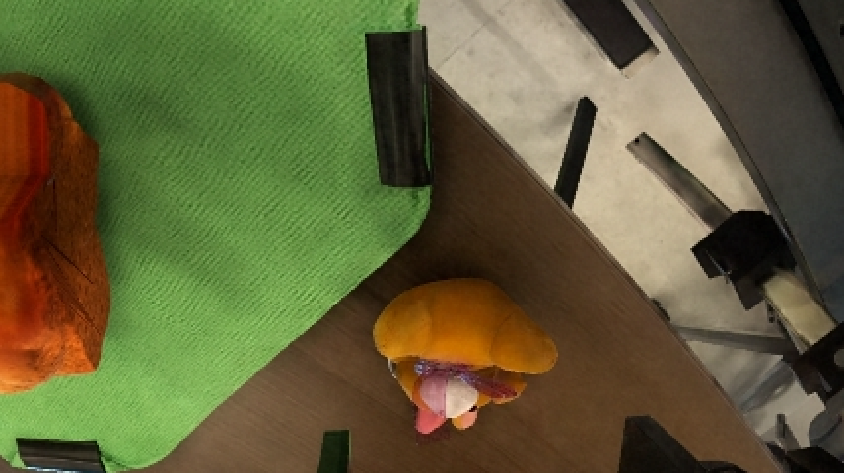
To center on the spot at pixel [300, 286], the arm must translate left.
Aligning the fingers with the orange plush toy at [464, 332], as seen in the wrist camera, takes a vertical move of 0.9 inches up.
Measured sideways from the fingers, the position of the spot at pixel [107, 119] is 4.5 inches left.
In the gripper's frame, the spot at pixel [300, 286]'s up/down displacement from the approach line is 1.3 inches up.
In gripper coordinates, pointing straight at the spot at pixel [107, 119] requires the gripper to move up.
